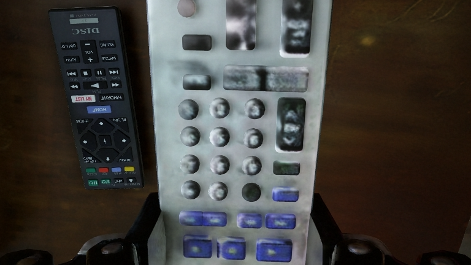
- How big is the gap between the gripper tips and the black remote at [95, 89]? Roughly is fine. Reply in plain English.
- The gap is 7 inches.
